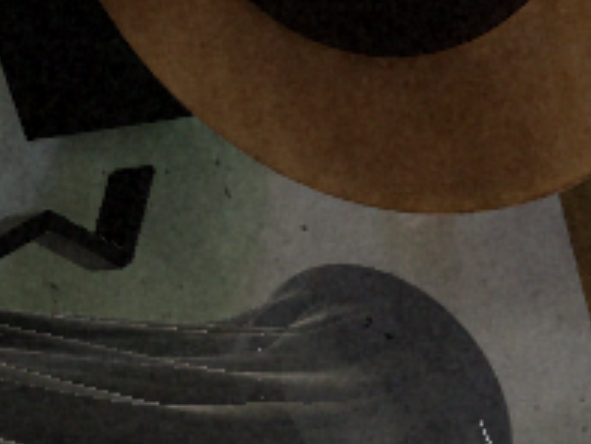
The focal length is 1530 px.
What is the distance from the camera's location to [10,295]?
0.383m

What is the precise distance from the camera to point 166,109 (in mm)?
319

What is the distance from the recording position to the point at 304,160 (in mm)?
194

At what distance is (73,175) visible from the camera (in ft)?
1.162

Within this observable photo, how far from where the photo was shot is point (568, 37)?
0.166 m

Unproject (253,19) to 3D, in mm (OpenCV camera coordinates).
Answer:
(-5, -25, 190)

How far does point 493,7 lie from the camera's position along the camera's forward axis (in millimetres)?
170

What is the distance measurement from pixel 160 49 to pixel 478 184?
0.157ft

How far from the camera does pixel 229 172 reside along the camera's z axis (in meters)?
0.326

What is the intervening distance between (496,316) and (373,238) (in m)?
0.030

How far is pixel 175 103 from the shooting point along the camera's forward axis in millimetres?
317

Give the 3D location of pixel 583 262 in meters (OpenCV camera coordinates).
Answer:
(0.041, 0.006, 0.219)

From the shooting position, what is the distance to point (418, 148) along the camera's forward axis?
0.183 meters

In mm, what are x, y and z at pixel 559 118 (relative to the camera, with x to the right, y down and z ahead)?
(30, -12, 170)
